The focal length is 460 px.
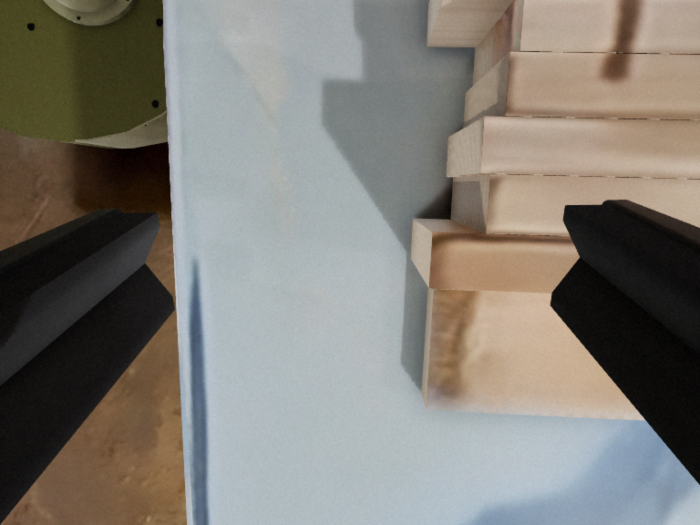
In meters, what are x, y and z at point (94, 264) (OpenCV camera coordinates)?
(-0.039, 0.000, 0.070)

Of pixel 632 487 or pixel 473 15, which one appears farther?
pixel 632 487

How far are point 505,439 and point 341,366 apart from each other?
9.2 cm

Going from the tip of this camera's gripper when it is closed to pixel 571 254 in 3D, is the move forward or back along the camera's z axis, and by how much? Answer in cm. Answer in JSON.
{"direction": "forward", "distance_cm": 4.7}

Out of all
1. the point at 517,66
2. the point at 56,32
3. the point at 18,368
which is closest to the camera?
the point at 18,368

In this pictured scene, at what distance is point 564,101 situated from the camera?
147 mm

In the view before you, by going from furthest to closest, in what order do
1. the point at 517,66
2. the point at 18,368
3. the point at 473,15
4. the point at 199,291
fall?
the point at 199,291
the point at 473,15
the point at 517,66
the point at 18,368

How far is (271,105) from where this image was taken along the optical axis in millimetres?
214

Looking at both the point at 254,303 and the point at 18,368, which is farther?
the point at 254,303

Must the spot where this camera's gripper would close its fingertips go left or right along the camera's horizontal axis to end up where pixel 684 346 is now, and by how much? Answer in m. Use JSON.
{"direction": "right", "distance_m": 0.043}

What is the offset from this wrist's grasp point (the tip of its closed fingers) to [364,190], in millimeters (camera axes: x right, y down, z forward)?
(4, -28, 111)

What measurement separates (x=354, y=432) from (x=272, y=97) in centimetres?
17.1

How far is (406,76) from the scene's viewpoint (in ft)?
0.690

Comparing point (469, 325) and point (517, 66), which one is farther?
point (469, 325)

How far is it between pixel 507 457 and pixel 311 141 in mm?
187

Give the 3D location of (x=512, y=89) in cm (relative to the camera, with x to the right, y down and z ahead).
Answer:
(5.2, -5.5, 14.7)

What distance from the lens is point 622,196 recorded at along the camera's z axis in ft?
0.496

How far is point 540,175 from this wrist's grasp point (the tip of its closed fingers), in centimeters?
7.7

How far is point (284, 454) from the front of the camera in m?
0.243

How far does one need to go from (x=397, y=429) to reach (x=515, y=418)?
0.060 metres

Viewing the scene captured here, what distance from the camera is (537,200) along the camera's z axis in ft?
0.500

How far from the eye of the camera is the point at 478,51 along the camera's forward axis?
7.92 inches

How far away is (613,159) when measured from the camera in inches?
5.89

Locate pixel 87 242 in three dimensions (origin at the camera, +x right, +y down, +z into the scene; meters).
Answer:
(-0.042, -0.003, 0.075)

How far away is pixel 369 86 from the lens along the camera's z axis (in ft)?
0.694

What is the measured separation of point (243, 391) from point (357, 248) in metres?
0.095

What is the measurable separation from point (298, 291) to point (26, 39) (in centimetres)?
85.2
